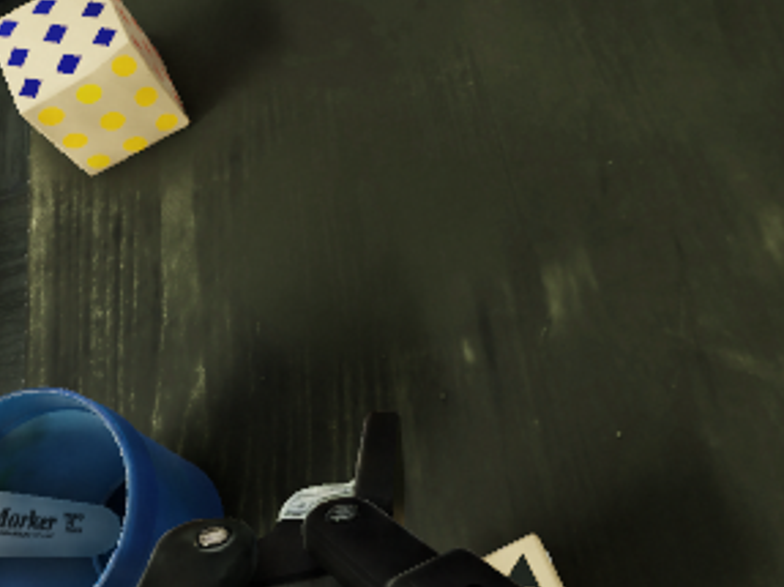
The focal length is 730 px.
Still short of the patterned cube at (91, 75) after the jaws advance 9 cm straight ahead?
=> Yep.
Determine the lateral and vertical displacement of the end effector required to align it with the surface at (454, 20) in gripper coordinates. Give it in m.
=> Left 0.033 m, then up 0.104 m.
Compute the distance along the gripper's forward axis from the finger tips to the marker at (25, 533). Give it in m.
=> 0.048 m.
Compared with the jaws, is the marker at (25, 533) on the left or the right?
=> Left.
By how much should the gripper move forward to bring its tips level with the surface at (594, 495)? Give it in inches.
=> 3.2 in.
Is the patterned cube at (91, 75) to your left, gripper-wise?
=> Yep.
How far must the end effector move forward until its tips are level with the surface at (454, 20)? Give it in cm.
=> 22.1 cm.
